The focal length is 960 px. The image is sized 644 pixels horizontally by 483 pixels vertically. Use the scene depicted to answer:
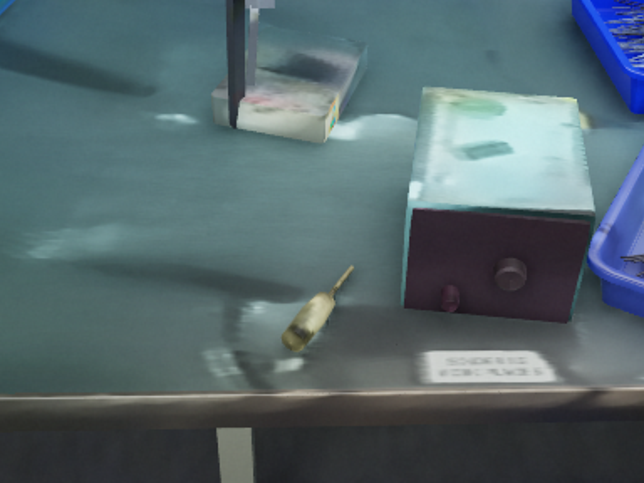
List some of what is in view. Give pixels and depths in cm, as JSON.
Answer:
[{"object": "teal soldering station", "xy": [485, 215], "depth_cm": 64.4}, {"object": "beige screwdriver", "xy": [306, 329], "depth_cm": 67.1}]

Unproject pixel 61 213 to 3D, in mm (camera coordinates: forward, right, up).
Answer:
(802, -213, 23)

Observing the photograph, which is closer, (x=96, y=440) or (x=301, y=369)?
(x=301, y=369)

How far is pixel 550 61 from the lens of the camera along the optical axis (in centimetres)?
101.7

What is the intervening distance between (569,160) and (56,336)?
15.26 inches

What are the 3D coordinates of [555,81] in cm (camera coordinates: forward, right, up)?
(98.3, 24.4, 16.7)

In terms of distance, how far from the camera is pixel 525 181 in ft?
2.19

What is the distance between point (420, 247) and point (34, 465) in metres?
1.06

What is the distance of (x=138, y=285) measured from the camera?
0.73 meters

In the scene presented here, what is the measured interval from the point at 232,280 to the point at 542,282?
0.23 m

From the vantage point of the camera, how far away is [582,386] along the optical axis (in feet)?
2.15

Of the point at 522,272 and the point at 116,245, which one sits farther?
the point at 116,245

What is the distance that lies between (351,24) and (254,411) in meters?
0.56

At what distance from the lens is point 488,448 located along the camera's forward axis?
5.100 feet

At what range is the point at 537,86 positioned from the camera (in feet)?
3.20

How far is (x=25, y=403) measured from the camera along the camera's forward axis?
650 millimetres

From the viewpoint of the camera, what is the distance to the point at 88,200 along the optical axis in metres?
0.82

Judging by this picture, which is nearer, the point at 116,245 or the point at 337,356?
the point at 337,356
